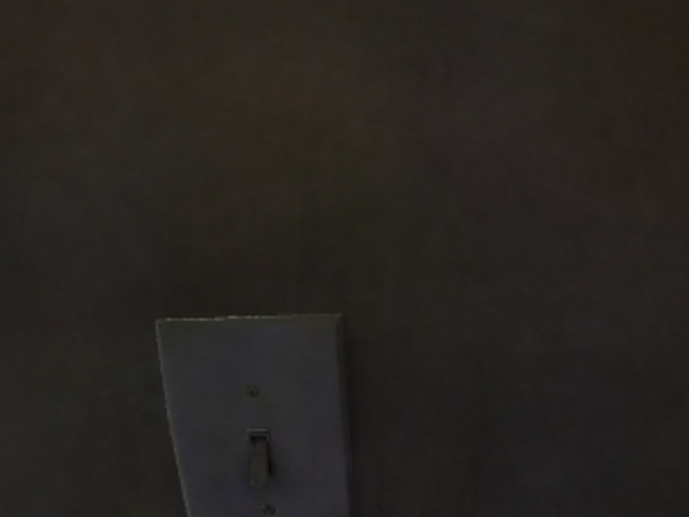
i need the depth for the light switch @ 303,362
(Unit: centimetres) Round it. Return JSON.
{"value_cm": 22}
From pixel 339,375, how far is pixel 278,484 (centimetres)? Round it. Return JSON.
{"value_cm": 6}
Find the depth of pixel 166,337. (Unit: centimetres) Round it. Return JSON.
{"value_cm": 22}
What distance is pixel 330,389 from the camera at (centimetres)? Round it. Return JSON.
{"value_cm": 23}
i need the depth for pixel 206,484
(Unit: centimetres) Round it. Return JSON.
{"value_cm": 23}
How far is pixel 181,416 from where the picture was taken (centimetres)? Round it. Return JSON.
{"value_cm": 23}
